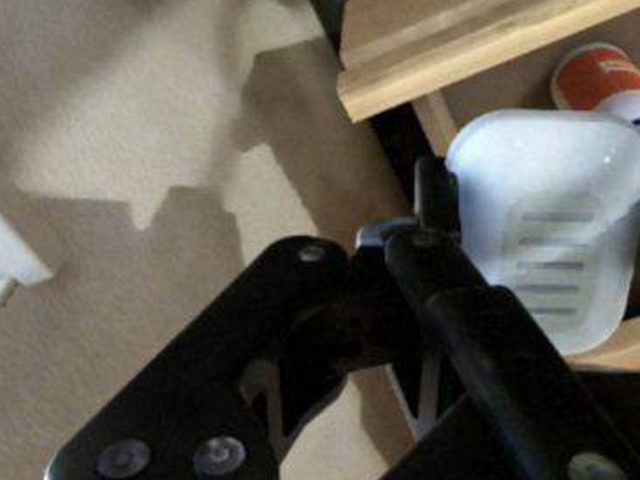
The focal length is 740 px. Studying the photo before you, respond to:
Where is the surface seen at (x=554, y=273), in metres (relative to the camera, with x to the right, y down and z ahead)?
(0.051, 0.007, 0.155)

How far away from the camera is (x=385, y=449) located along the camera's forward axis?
56.0 centimetres

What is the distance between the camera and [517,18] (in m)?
0.304

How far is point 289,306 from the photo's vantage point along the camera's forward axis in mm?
106

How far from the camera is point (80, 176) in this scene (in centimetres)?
32.1

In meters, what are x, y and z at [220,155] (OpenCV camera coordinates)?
(-0.060, -0.053, 0.463)

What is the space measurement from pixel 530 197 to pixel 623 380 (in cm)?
5.9

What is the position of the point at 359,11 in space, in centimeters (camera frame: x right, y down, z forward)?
(2.3, -12.9, 40.9)

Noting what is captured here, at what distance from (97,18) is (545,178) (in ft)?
0.983

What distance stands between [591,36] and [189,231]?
0.842 feet

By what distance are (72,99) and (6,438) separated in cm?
15.5

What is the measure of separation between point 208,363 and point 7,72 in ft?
0.804

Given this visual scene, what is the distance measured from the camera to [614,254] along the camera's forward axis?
0.501 ft

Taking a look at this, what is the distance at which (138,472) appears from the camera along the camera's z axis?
0.260 ft

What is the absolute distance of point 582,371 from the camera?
96 millimetres

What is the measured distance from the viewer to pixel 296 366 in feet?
0.408

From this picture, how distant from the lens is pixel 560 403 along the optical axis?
8.1 centimetres
